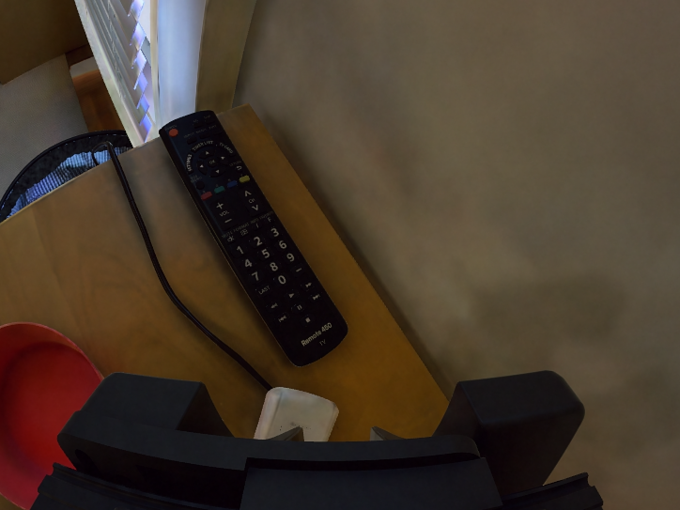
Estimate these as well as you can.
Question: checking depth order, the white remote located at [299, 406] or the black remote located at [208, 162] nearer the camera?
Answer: The white remote, I think.

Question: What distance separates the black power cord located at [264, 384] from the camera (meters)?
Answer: Roughly 0.222 m from the viewpoint.

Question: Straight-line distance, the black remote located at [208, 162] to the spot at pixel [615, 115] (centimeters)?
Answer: 25.1 cm or so.

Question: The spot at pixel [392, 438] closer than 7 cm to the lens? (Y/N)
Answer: N

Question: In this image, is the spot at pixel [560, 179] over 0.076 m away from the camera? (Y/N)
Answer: Y

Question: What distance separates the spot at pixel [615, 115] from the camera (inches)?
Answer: I'd say 4.2 in.

